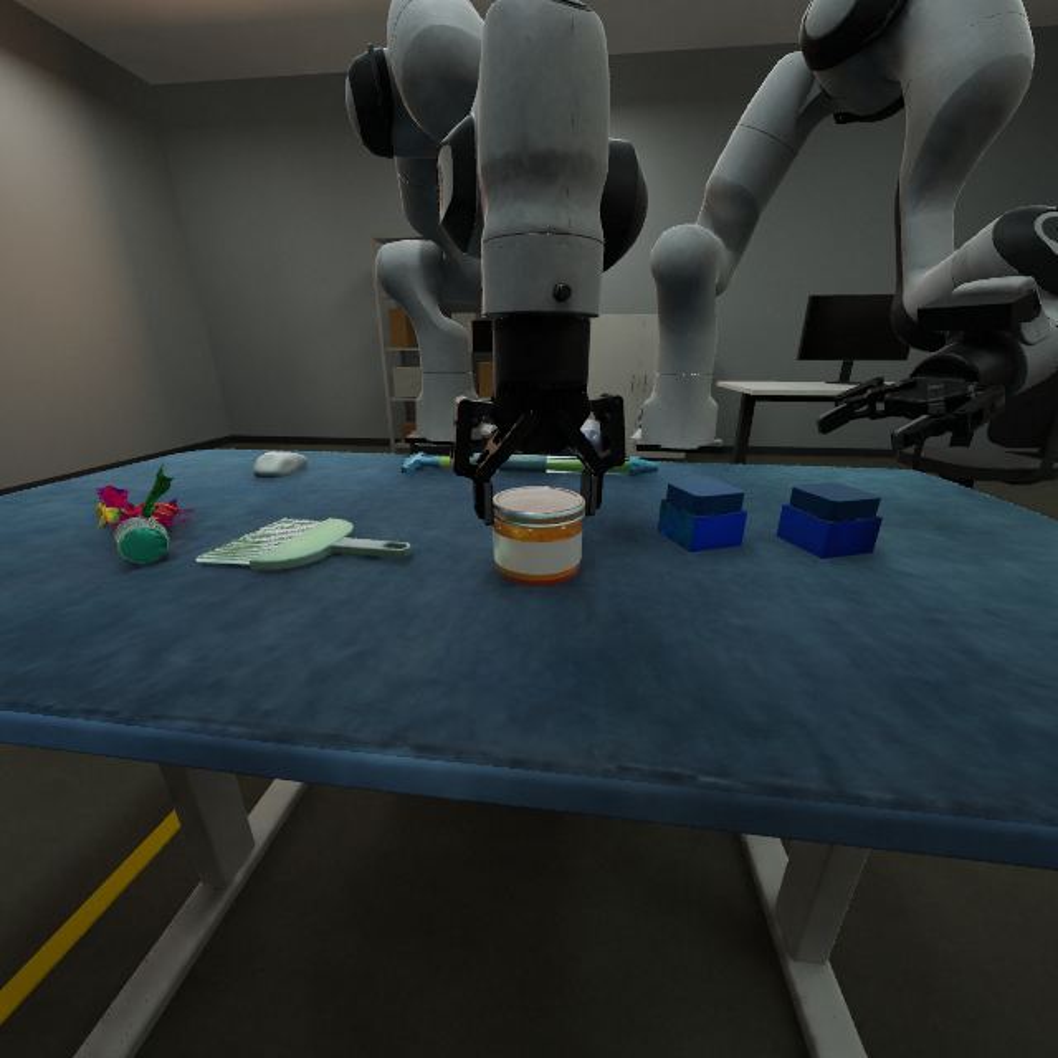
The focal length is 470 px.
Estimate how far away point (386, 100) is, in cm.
57.9
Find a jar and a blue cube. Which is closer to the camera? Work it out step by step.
Jar: at (528, 557), depth ~ 38.6 cm
Blue cube: at (713, 523), depth ~ 46.2 cm
Compare the depths: 38.6 < 46.2
Answer: jar
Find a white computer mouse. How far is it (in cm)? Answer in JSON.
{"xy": [291, 463], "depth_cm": 75.9}
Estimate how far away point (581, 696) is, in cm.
27.1
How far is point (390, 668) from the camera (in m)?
0.295
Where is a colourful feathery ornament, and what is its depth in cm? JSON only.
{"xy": [133, 523], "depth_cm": 43.6}
